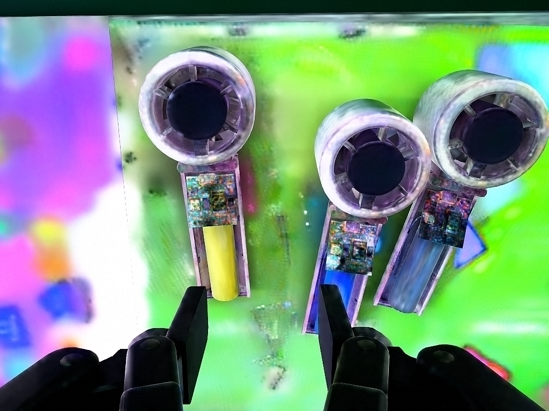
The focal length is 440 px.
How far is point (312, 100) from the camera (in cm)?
27.8
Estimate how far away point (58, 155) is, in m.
0.283
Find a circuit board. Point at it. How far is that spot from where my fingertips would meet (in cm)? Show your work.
Where the fingertips would meet: pixel (262, 308), depth ≈ 16.2 cm
Circuit board: pixel (212, 195), depth ≈ 25.6 cm
Forward = object depth - fingertip depth = 25.6 - 16.2 = 9.4 cm
Right of the fingertips ≈ -3.2 cm
Down from the fingertips ≈ -4.4 cm
Total distance = √(forward² + right² + down²) = √(9.4² + (-3.2)² + (-4.4)²) = 10.9 cm
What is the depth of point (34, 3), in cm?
27.0
